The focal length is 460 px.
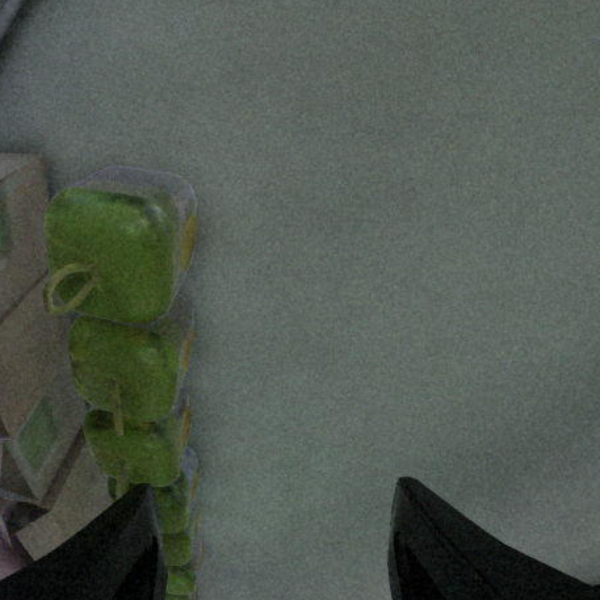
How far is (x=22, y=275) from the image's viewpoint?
15.8 centimetres

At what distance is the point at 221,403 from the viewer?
0.224 meters

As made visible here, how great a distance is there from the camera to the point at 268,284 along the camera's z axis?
0.183 metres

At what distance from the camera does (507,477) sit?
0.240m

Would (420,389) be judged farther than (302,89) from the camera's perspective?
Yes

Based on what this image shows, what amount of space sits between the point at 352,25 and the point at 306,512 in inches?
10.60

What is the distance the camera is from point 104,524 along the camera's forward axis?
0.068m

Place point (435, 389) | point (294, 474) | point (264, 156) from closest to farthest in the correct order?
point (264, 156) < point (435, 389) < point (294, 474)

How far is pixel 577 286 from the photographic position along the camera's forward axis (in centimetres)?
16.9

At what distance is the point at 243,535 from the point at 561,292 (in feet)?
0.869

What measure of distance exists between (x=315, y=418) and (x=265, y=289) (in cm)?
7.7

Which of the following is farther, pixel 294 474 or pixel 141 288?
pixel 294 474

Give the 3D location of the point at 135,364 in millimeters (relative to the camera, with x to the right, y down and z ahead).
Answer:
(-59, 23, 155)

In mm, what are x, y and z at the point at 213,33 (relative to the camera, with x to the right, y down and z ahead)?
(-28, -88, 131)

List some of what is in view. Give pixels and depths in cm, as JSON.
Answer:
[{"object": "green case", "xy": [131, 365], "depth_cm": 15.5}]

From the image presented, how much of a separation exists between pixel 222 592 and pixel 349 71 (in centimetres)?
44.5

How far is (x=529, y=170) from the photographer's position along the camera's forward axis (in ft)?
0.479

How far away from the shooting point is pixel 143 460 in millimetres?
186
